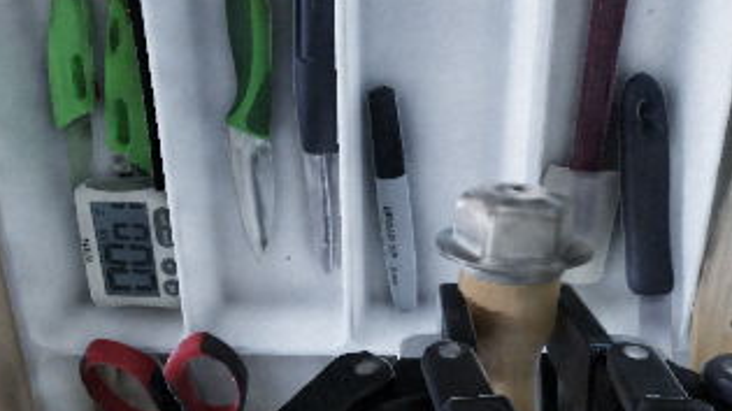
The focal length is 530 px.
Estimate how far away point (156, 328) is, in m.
0.316
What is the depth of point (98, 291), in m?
0.324
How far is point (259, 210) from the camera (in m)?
0.319
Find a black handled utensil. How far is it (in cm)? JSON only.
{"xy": [649, 163], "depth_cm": 29.0}
